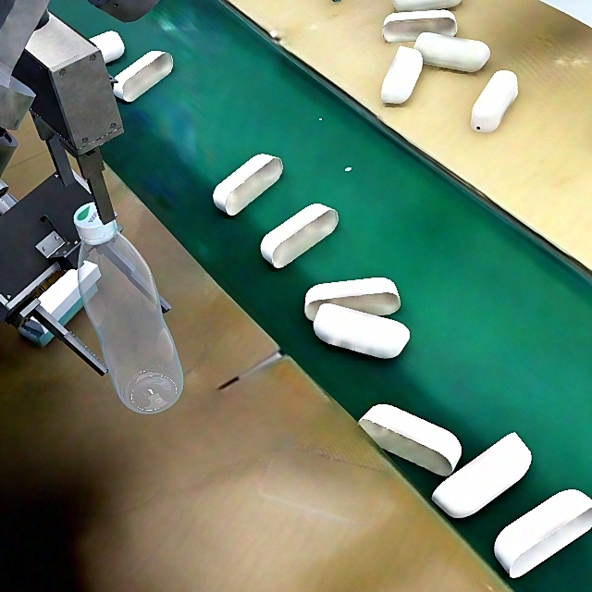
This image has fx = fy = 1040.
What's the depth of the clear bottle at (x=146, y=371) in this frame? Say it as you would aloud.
three feet
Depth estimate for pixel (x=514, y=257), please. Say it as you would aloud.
four feet
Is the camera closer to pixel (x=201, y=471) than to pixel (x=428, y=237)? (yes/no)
yes
